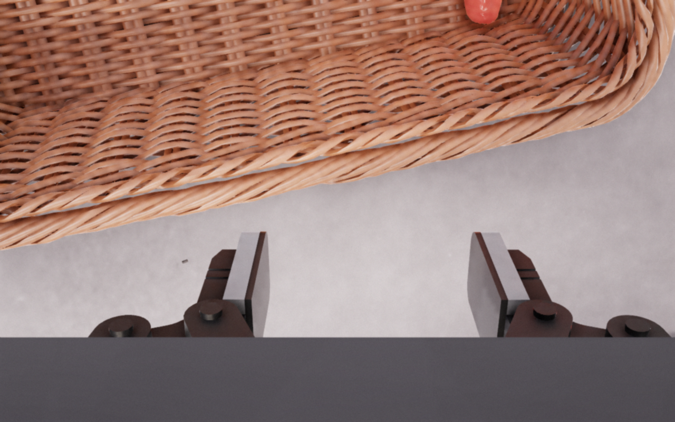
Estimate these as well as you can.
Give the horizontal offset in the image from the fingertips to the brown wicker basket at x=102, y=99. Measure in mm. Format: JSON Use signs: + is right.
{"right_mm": -101}
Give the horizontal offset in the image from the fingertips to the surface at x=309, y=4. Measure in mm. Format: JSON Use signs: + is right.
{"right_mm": -20}
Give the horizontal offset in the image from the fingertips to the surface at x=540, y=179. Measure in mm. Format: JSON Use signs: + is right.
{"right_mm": 86}
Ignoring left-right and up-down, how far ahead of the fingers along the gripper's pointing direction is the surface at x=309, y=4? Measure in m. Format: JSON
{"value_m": 0.123}
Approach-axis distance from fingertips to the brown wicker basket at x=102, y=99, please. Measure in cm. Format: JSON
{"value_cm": 10.3}
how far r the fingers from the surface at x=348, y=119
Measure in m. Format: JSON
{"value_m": 0.083}
